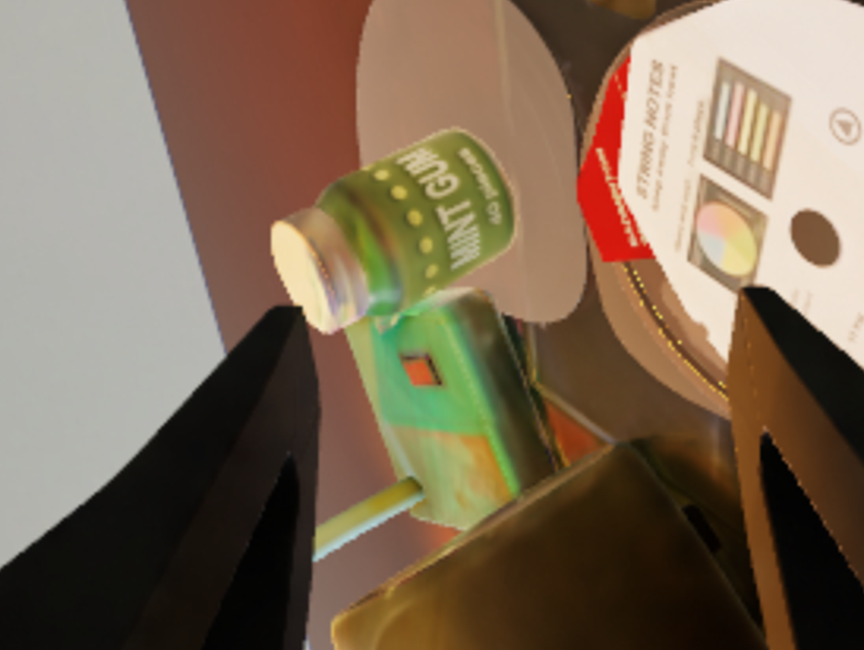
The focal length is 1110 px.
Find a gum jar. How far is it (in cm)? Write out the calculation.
Location: (370, 250)
Edges: (287, 287), (507, 177)
Span in pixels = sqrt((507 - 287)^2 + (287 - 177)^2) = 246 px
Actual span ≈ 8.0 cm
Depth = focal length * actual span / span in pixels = 1110 * 8.0 / 246 = 36.1 cm
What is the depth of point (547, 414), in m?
0.426
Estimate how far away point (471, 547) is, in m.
0.315
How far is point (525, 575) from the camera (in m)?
0.314
